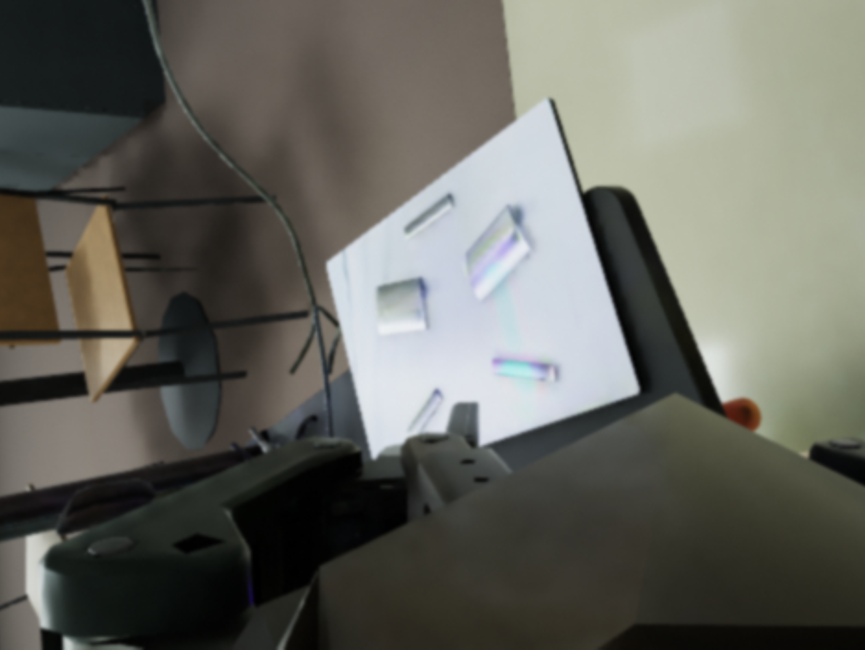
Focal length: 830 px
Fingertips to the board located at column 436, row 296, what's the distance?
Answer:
About 43.0 cm
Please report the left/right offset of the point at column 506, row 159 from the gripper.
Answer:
1.8 cm left
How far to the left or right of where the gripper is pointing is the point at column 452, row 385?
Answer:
5.8 cm left
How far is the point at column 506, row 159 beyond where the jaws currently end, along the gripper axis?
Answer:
About 36.6 cm
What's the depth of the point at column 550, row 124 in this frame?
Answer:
About 52.6 cm
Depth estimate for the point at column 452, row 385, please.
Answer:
About 61.3 cm
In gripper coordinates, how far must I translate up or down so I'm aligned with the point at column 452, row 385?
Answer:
6.6 cm down
